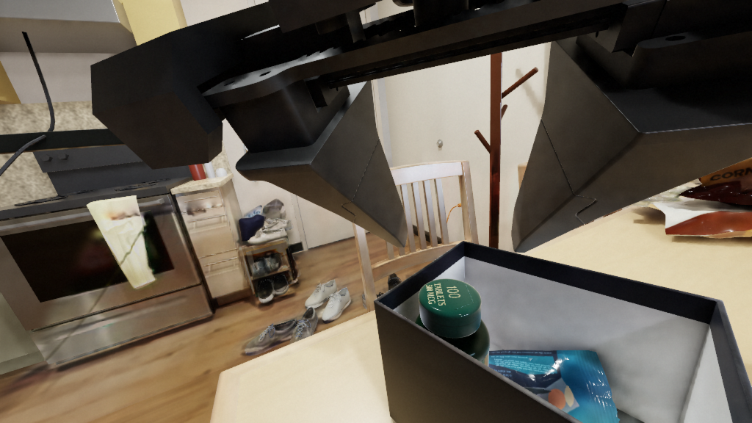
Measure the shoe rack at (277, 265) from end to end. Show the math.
Physical span ≈ 71.2 cm
Endpoints: (258, 205), (284, 294)
Apparent span = √((284 − 258)² + (294 − 205)²) = 93 px
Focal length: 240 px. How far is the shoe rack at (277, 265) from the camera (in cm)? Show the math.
Depth = focal length × physical span ÷ apparent span = 240 × 71.2 ÷ 93 = 183.7 cm
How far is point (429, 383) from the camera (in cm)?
14.4
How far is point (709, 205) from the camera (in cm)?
42.7
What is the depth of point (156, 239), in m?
1.367
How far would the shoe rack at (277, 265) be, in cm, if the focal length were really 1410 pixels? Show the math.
Depth = focal length × physical span ÷ apparent span = 1410 × 71.2 ÷ 93 = 1079.5 cm
